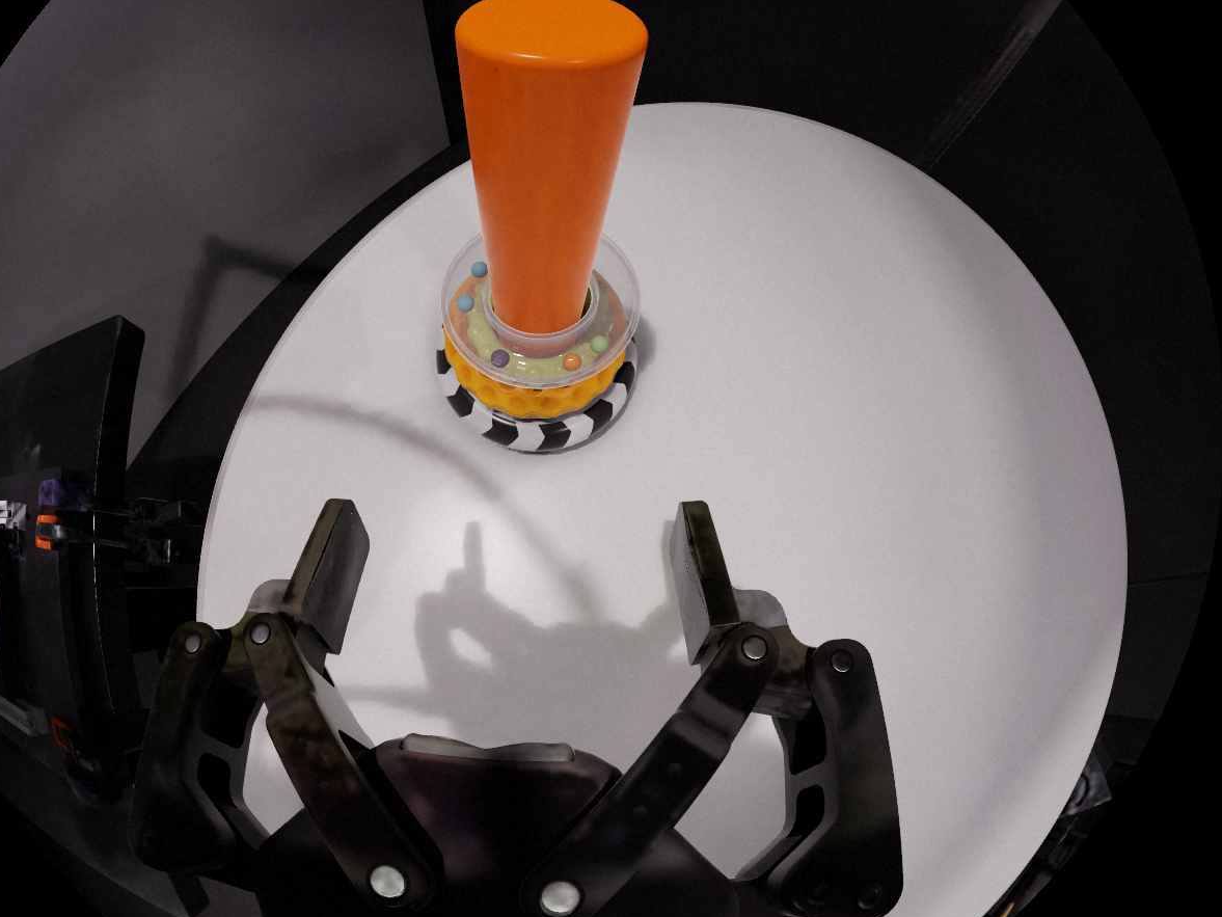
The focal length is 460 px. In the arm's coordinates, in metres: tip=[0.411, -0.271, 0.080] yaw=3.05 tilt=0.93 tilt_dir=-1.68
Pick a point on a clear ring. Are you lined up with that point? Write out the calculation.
Clear ring: pixel (568, 354)
Going straight down, the gripper lands at: (530, 516)
Gap right in the picture ≈ 0.016 m
Gap up in the picture ≈ 0.052 m
Picture right, in the arm's axes = (cos(yaw), sin(yaw)) = (cos(3.05), sin(3.05)) = (-0.996, 0.091)
Picture up, in the arm's axes = (-sin(yaw), cos(yaw)) = (-0.091, -0.996)
Move = gap right × picture right + gap up × picture up = 0.016 × (-0.996, 0.091) + 0.052 × (-0.091, -0.996) = (-0.021, -0.050) m
Goal = tip + move = (0.411, -0.271) + (-0.021, -0.050) = (0.390, -0.321) m
Length of the move = √((-0.021)² + (-0.050)²) = 0.054 m
Lined up (within 0.02 m)? 0.054 ≥ 0.02, so no
